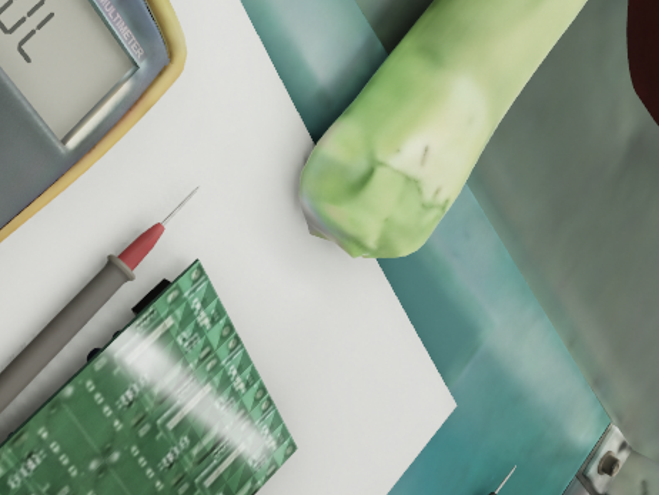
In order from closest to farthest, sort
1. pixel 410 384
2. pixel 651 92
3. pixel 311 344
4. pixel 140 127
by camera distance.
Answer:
pixel 651 92
pixel 140 127
pixel 311 344
pixel 410 384

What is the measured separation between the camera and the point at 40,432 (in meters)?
0.439

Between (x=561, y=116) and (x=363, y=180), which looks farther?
(x=561, y=116)

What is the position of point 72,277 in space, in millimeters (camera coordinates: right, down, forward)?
(-92, 11, 441)

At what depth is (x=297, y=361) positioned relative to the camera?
0.553m

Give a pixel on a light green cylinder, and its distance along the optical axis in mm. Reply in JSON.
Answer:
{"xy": [507, 22], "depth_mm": 515}

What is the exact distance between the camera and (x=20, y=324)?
0.432 m

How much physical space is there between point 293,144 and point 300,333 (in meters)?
0.093

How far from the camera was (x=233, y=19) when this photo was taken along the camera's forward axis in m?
0.451

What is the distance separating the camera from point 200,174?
46.8 cm

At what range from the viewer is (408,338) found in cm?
61.0

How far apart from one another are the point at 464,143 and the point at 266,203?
88 mm

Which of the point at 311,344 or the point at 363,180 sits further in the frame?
the point at 311,344

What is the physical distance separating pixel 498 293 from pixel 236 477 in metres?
0.202

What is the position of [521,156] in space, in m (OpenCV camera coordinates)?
(0.098, -0.047, 0.635)

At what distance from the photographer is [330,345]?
56.6 centimetres

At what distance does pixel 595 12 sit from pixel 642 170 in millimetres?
133

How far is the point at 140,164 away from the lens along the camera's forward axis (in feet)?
1.459
